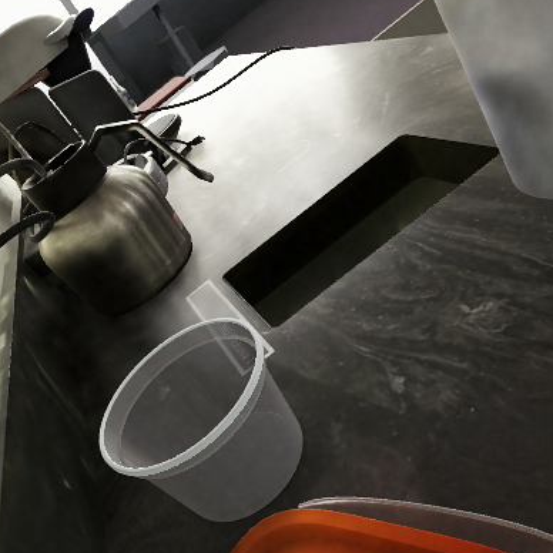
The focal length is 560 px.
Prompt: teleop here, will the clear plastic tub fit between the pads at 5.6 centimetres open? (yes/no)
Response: No

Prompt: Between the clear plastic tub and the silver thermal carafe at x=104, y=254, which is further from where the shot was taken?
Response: The silver thermal carafe

